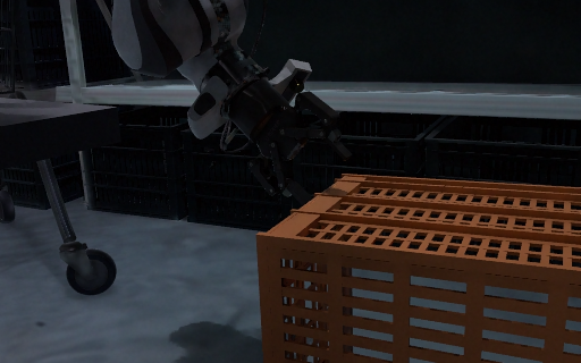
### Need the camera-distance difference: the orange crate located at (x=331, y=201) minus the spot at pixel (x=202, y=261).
-652 mm, approximately.

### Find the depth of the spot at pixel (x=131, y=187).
That's 1738 mm.

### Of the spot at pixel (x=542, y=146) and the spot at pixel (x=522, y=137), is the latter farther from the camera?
yes

